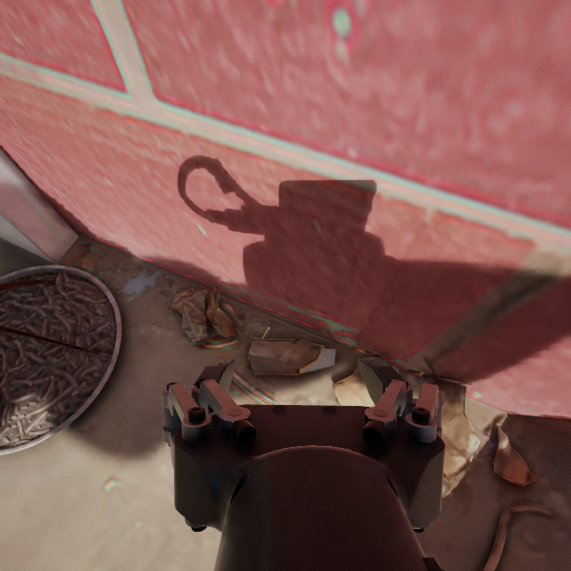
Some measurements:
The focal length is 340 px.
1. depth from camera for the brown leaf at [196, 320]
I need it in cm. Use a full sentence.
The estimated depth of the brown leaf at [196, 320] from the camera is 30 cm.
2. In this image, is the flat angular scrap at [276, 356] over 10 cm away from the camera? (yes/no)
Yes
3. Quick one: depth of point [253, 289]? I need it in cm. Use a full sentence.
From where the picture was taken, point [253, 289] is about 28 cm away.
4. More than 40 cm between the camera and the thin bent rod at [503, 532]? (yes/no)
No
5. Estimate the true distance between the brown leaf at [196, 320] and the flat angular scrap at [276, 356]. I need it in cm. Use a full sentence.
A string stretched from the brown leaf at [196, 320] to the flat angular scrap at [276, 356] would measure 8 cm.
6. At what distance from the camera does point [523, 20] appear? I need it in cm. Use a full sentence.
From the viewpoint of this photo, point [523, 20] is 8 cm away.
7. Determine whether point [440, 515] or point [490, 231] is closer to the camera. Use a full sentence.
Of point [440, 515] and point [490, 231], the shallower in depth is point [490, 231].
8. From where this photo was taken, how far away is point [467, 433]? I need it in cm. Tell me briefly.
Point [467, 433] has a depth from the camera of 24 cm.
